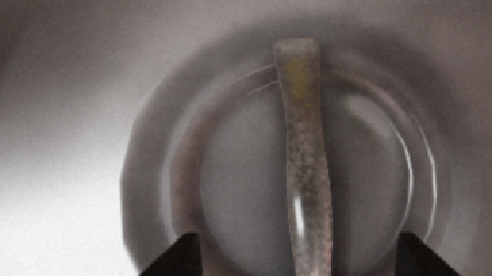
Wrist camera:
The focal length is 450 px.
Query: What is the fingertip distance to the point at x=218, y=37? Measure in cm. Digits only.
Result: 8.8
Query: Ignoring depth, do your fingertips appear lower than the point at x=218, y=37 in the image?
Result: yes
